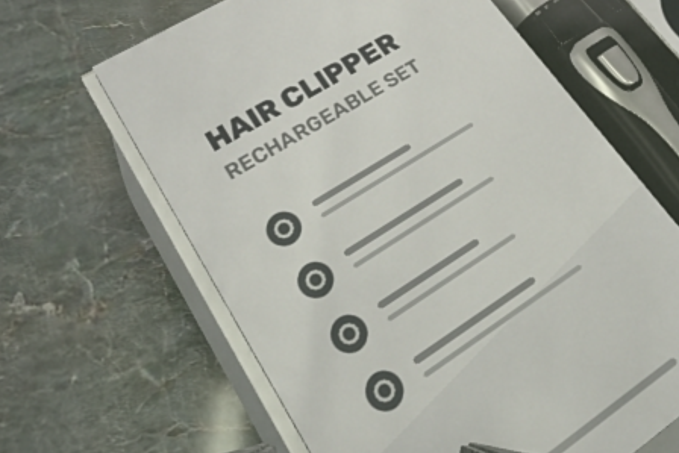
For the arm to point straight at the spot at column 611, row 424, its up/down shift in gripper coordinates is 56 mm down.
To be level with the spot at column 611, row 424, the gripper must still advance 59 mm.
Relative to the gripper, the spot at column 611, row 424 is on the right.
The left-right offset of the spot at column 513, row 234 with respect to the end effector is 52 mm right.
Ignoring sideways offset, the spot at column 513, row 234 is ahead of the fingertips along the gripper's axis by 95 mm.
